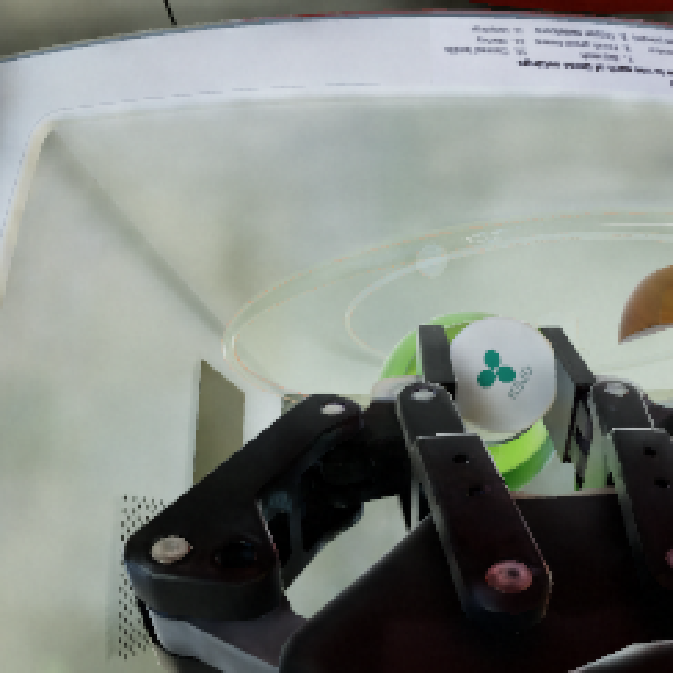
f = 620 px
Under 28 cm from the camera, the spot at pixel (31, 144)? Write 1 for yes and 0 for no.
1
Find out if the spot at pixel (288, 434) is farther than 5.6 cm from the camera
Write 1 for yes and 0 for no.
1
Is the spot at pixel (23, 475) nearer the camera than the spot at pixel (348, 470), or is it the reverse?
The spot at pixel (348, 470)
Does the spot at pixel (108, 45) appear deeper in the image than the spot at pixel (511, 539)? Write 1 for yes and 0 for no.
1
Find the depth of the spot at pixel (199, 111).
16.8 cm
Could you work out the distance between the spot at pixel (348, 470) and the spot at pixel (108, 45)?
14.9 cm
